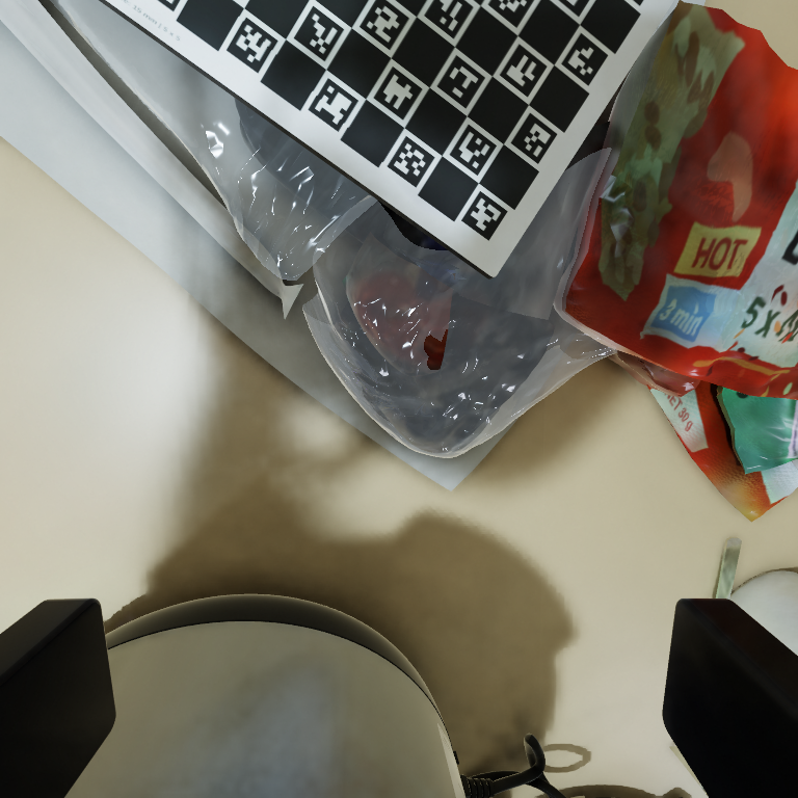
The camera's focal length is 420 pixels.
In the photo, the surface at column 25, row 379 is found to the left of the gripper.
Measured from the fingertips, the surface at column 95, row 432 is 244mm away.
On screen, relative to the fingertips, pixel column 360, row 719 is lower.
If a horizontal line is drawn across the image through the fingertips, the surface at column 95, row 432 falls above it.
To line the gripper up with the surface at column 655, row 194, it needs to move 124mm to the right.
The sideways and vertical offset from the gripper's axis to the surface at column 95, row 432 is 174mm to the left and 12mm down.
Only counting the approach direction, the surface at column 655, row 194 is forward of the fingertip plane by 150mm.
